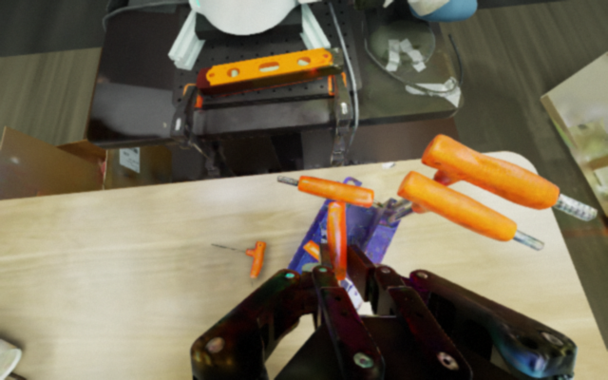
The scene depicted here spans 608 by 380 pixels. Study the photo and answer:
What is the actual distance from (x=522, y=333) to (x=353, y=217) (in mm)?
314

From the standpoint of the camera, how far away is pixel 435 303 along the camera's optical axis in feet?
0.390

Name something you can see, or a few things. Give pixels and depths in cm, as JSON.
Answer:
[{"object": "orange spirit level", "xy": [256, 71], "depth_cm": 33.5}]

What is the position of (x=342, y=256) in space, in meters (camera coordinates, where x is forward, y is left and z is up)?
(0.159, -0.027, -0.047)

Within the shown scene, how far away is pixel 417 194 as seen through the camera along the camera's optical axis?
7.14 inches

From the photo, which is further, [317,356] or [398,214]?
[398,214]

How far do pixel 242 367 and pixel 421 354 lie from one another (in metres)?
0.055

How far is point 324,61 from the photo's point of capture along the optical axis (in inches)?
12.89

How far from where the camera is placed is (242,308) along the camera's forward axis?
9.0cm

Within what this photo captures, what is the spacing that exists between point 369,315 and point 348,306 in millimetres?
13

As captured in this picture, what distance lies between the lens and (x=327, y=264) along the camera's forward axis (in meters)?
0.131

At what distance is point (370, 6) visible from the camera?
299 millimetres

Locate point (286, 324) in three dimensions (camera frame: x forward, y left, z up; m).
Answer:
(0.111, 0.009, -0.067)

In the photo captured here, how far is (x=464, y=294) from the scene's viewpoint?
0.102 meters

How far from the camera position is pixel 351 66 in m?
0.347

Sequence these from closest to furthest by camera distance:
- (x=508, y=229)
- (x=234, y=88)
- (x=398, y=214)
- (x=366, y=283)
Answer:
1. (x=366, y=283)
2. (x=508, y=229)
3. (x=398, y=214)
4. (x=234, y=88)

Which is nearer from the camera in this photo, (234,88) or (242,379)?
(242,379)

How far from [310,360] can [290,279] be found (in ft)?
0.135
